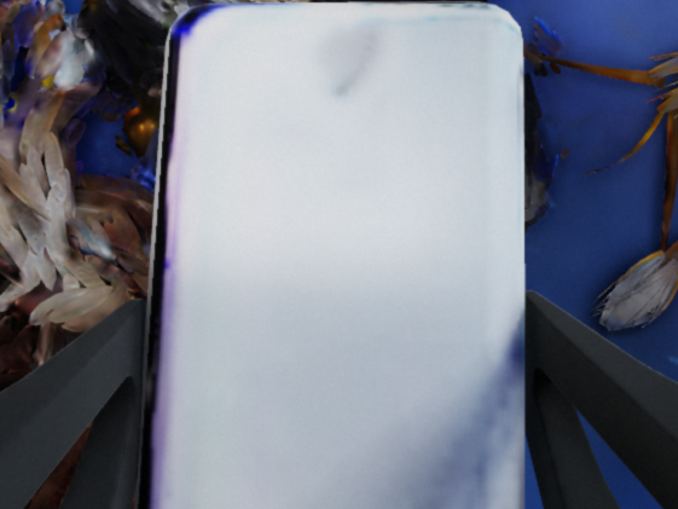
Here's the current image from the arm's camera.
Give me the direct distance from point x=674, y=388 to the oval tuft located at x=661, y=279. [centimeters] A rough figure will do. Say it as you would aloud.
twenty-four centimetres
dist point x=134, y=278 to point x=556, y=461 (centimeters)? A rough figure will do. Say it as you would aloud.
nineteen centimetres
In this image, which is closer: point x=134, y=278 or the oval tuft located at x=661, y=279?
point x=134, y=278
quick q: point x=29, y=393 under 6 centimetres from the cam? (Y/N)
N
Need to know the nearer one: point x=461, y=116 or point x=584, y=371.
point x=584, y=371
